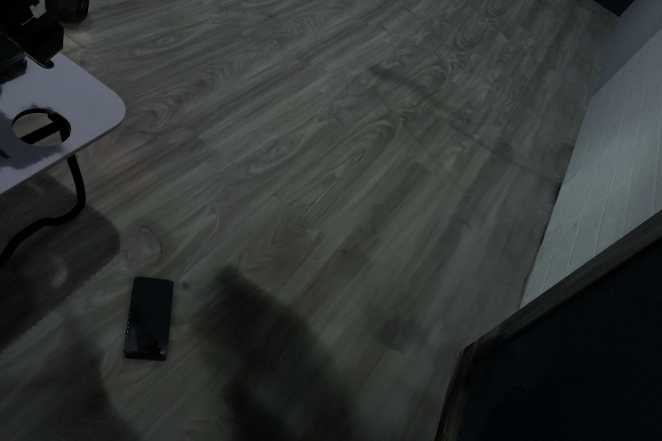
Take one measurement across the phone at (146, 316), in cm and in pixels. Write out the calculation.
Real size ≈ 7.4 cm
Edges: (128, 315), (170, 319)
Apparent size = √((170 - 128)² + (319 - 315)²) = 42 px
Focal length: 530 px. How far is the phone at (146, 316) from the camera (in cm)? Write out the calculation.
Distance = focal length × real size / apparent size = 530 × 7.4 / 42 = 93.4 cm
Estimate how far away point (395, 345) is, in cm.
111.5
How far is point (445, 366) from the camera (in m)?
1.126
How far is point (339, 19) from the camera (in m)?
1.905
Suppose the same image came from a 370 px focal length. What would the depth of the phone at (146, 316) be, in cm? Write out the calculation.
Distance = focal length × real size / apparent size = 370 × 7.4 / 42 = 65.2 cm
